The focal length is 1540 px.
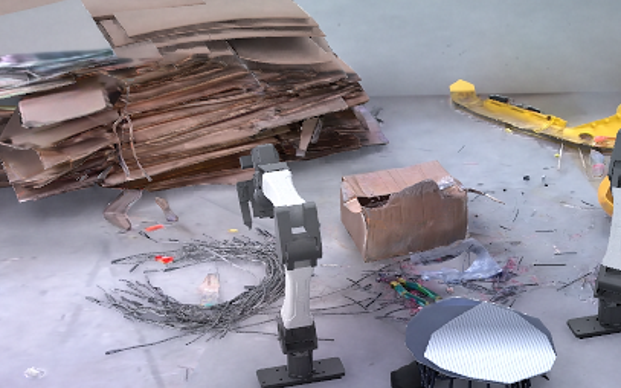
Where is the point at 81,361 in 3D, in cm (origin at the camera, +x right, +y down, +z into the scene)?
(-54.5, 39.8, 365.0)

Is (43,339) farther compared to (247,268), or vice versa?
(247,268)

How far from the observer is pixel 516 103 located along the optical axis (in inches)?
192.14

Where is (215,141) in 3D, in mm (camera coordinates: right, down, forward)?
(-269, -149, 4360)

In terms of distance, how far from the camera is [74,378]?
3587mm

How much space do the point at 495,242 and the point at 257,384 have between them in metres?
0.879

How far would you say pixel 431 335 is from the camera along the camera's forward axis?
11.331 ft

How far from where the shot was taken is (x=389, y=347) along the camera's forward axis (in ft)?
11.970

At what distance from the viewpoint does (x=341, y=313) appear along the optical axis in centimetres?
378.7

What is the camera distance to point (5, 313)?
3.859 metres

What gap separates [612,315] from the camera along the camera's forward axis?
3.639 m

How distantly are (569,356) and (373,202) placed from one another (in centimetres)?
85.6

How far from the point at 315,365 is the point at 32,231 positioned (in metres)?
1.079

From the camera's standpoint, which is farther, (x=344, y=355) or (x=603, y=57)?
(x=603, y=57)

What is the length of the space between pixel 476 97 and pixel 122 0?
115.5 cm

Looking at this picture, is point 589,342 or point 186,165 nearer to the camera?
point 589,342

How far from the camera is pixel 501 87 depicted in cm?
499.4
